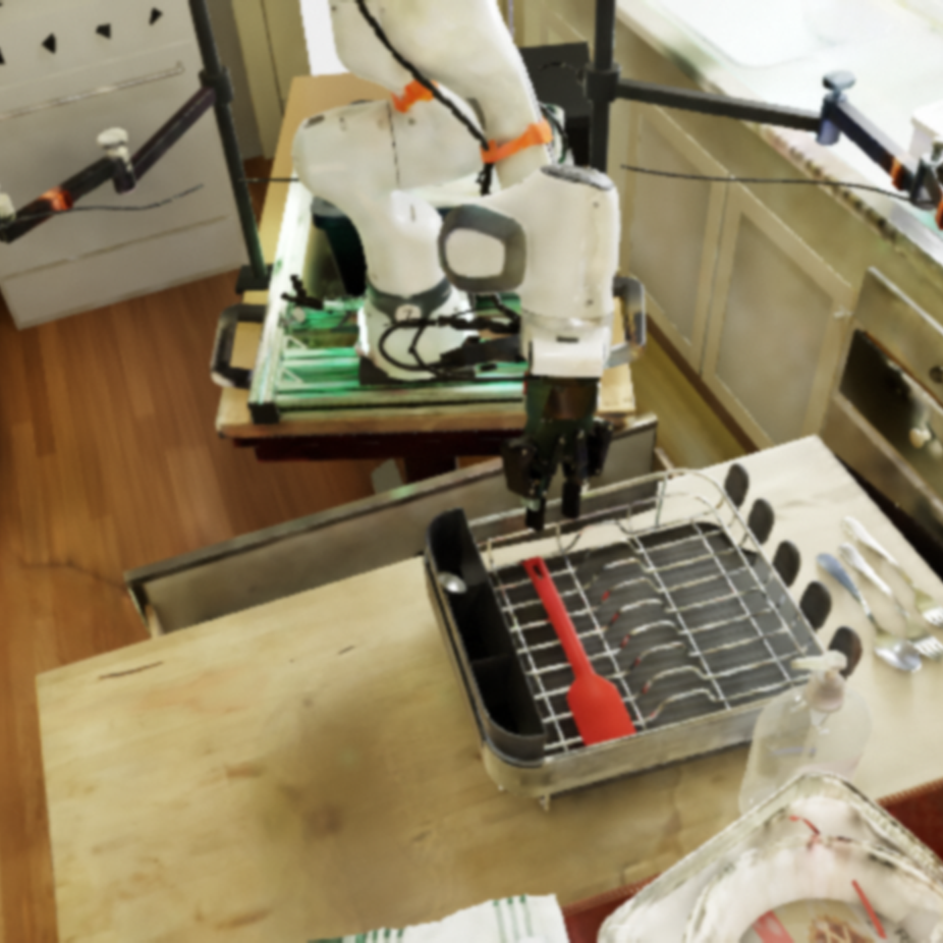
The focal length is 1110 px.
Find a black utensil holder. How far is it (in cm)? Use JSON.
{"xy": [474, 657], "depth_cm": 124.3}
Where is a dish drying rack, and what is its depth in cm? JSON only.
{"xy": [706, 735], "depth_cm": 109.9}
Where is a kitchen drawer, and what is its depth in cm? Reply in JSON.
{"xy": [898, 311], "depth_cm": 181.5}
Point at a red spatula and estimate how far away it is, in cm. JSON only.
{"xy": [594, 702], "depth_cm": 117.8}
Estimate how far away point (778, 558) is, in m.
1.211
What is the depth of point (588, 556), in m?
1.299
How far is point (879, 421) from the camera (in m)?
1.966
